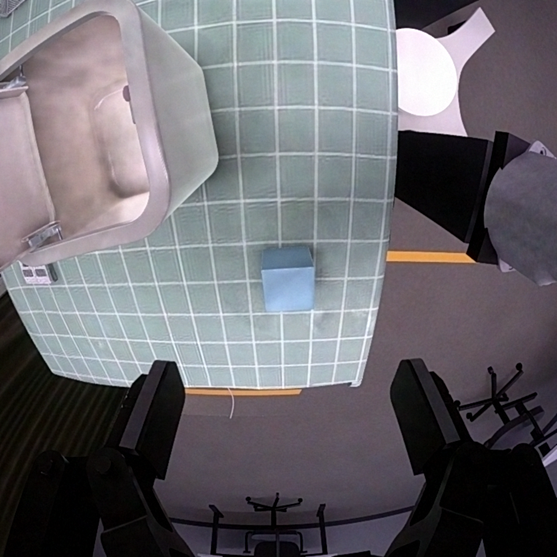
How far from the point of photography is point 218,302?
351 mm

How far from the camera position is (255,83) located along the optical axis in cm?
23.0

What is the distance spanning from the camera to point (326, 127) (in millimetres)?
254

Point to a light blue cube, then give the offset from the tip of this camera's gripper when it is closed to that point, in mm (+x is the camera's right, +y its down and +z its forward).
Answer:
(286, 278), offset (4, -35, 177)

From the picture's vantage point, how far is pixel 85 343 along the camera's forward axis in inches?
15.31

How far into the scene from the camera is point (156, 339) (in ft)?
1.251

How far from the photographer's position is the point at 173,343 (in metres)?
0.385

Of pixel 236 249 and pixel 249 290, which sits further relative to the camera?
pixel 249 290

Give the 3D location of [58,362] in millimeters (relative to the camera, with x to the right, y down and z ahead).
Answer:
(-423, 161, 416)

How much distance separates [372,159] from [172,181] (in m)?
0.221

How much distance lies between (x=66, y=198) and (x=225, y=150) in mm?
162

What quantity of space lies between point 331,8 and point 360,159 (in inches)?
6.67

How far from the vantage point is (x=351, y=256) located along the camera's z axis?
1.064 feet

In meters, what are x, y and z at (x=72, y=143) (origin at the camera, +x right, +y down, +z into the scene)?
(-0.198, -0.130, 0.201)

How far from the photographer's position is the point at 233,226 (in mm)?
304

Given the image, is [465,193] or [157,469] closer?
[157,469]

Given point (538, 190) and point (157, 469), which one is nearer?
point (157, 469)

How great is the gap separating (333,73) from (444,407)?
0.286 metres
